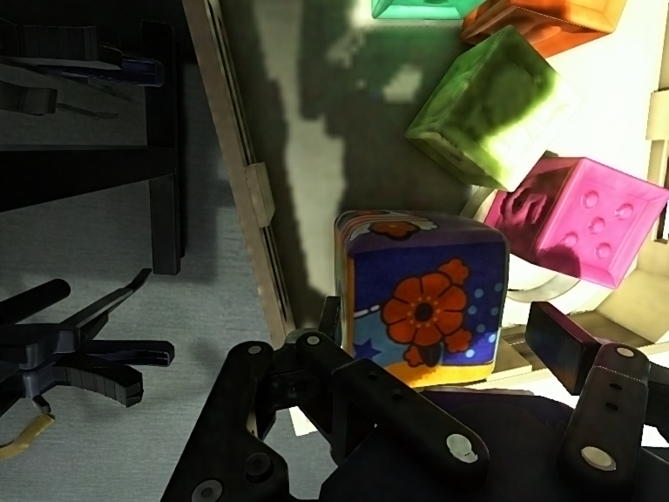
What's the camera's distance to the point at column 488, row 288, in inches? 6 in
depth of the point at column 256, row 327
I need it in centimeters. 104 cm
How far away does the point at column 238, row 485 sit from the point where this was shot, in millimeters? 62 mm
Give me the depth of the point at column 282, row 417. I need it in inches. 45 in
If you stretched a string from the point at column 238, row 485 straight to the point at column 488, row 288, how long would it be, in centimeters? 13 cm
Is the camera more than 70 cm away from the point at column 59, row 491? yes
